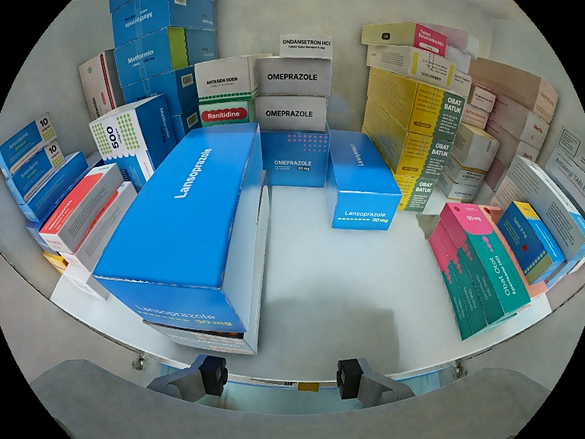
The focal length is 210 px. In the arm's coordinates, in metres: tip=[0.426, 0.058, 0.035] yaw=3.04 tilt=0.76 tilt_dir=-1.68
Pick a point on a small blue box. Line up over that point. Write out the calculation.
Small blue box: at (59, 161)
Spot straight below the gripper: (284, 376)
Gap right in the picture ≈ -0.302 m
Gap up in the picture ≈ 0.151 m
Picture right, in the arm's axes = (cos(yaw), sin(yaw)) = (cos(3.04), sin(3.04)) = (-0.995, 0.101)
Picture up, in the arm's axes = (-sin(yaw), cos(yaw)) = (-0.101, -0.995)
Move = gap right × picture right + gap up × picture up = -0.302 × (-0.995, 0.101) + 0.151 × (-0.101, -0.995) = (0.285, -0.181) m
Target = tip + move = (0.426, 0.058) + (0.285, -0.181) = (0.711, -0.123) m
Length of the move = √(0.285² + (-0.181)²) = 0.338 m
Lined up already (within 0.02 m)? 0.338 ≥ 0.02, so no
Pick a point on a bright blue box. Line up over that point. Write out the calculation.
Bright blue box: at (360, 187)
Spot straight below the gripper: (284, 376)
Gap right in the picture ≈ 0.081 m
Gap up in the picture ≈ 0.173 m
Picture right, in the arm's axes = (cos(yaw), sin(yaw)) = (cos(3.04), sin(3.04)) = (-0.995, 0.101)
Picture up, in the arm's axes = (-sin(yaw), cos(yaw)) = (-0.101, -0.995)
Move = gap right × picture right + gap up × picture up = 0.081 × (-0.995, 0.101) + 0.173 × (-0.101, -0.995) = (-0.098, -0.164) m
Target = tip + move = (0.426, 0.058) + (-0.098, -0.164) = (0.328, -0.106) m
Length of the move = √((-0.098)² + (-0.164)²) = 0.191 m
Lined up already (within 0.02 m)? 0.191 ≥ 0.02, so no
